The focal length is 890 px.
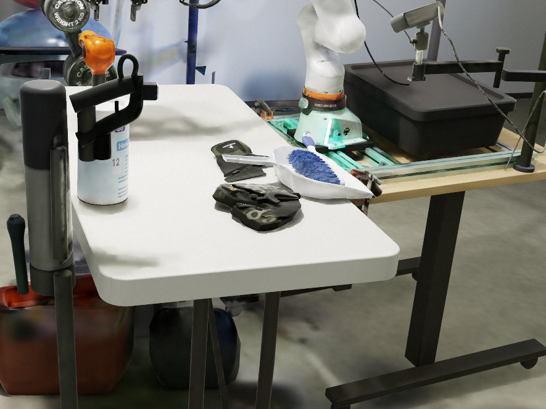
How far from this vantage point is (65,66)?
298.9 centimetres

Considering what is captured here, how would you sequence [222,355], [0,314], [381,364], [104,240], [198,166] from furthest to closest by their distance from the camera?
[381,364] > [222,355] > [0,314] > [198,166] > [104,240]

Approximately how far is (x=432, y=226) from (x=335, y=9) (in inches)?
27.93

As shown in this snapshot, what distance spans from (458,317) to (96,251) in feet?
6.512

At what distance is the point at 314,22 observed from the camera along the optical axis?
8.206 feet

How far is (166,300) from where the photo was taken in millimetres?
1630

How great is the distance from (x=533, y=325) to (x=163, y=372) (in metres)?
1.440

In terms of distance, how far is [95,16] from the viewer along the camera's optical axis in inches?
84.18

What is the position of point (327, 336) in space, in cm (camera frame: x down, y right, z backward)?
(46.3, 19.0, -313.7)

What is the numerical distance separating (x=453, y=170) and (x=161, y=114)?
85.7cm

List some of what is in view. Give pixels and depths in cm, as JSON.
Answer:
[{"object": "black patterned gloves", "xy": [270, 200], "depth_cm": 188.7}, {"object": "weight plates", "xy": [58, 8], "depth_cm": 274.7}]

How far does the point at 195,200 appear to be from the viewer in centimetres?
193.8

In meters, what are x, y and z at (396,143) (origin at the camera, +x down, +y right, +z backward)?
(-0.183, 0.372, -2.702)

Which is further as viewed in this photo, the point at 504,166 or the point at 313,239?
the point at 504,166

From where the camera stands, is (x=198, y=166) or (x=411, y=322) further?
(x=411, y=322)

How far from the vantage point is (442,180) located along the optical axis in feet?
8.434

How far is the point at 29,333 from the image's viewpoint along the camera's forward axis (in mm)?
2582

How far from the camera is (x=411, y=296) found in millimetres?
3465
